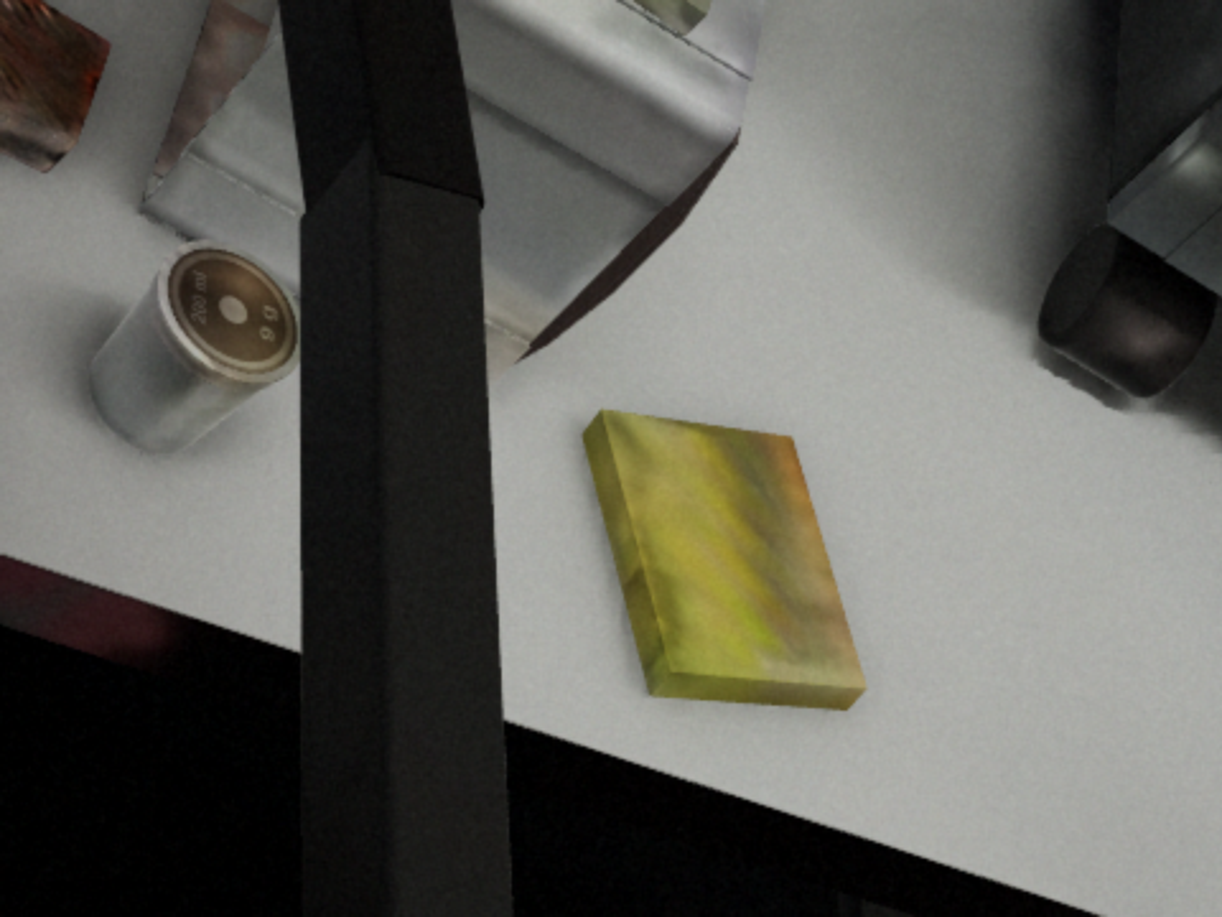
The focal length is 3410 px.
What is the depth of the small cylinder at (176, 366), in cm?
92.0
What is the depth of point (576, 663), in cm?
98.4
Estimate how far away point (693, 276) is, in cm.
111.1
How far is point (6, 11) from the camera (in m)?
0.97
